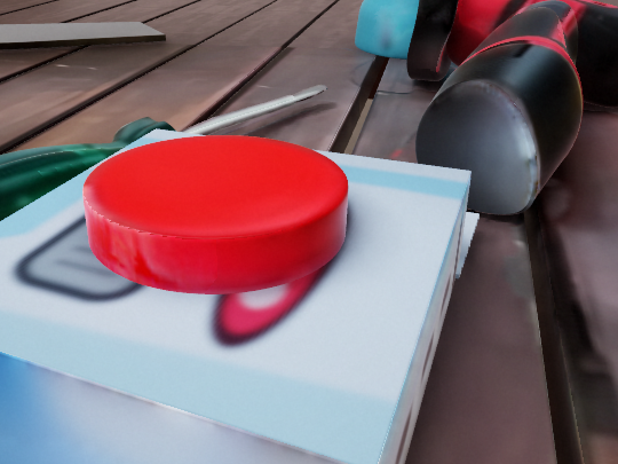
Question: how far away is the flat cardboard offcut at column 47, row 33 from the camera in this shot
Report lengths in inches. Round it. Use a full sentence.
Answer: The flat cardboard offcut at column 47, row 33 has a depth from the camera of 19 inches.

Question: I'm checking: the spot at pixel column 150, row 207 further than 4 inches from the camera? Write 1 for yes and 0 for no.
Answer: 1

Question: Give me the range from the camera to the spot at pixel column 4, row 87. Report lengths in inches. Round it. Use a full sentence.
Answer: The camera sees the spot at pixel column 4, row 87 at a depth of 14 inches.

Question: Which is nearer to the camera, would you say: the spot at pixel column 190, row 79 or the spot at pixel column 311, row 382? Use a full sentence.
Answer: Checking the spot at pixel column 190, row 79 against the spot at pixel column 311, row 382, the one with less depth is the spot at pixel column 311, row 382.

Question: What's the z-distance of the spot at pixel column 113, row 62 from the camera (inches)? Round it. Use a full sentence.
Answer: Seen from the camera, the spot at pixel column 113, row 62 lies at a depth of 17 inches.

Question: distance from camera to the spot at pixel column 586, row 364 (inches)? Round it. Use a full sentence.
Answer: The distance between the lens and the spot at pixel column 586, row 364 is 6 inches.

Question: Estimate the distance between the camera and the spot at pixel column 253, row 116. Report lengths in inches. Round it. Use a full sentence.
Answer: From where the picture was taken, the spot at pixel column 253, row 116 is about 12 inches away.

